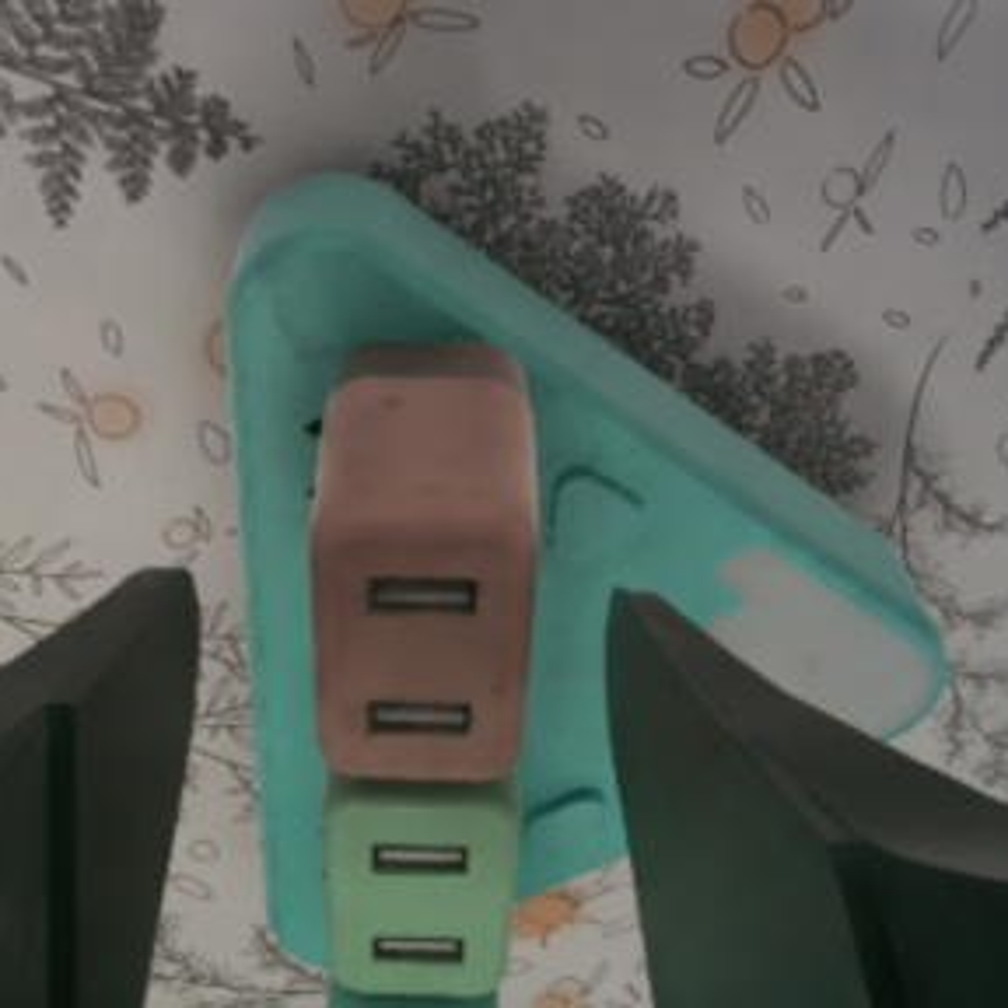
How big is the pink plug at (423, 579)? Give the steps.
Actual size ~ 5.8 cm
Edge pixels: (423, 340), (423, 780)
Apparent size = 780 - 340 = 440 px
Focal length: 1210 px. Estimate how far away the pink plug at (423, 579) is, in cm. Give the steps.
Depth = focal length * actual size / apparent size = 1210 * 5.8 / 440 = 15.9 cm
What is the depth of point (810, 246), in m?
0.210
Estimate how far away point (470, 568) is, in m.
0.133
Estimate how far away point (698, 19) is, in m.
0.186
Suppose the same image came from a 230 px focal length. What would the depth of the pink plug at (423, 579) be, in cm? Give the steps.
Depth = focal length * actual size / apparent size = 230 * 5.8 / 440 = 3.0 cm
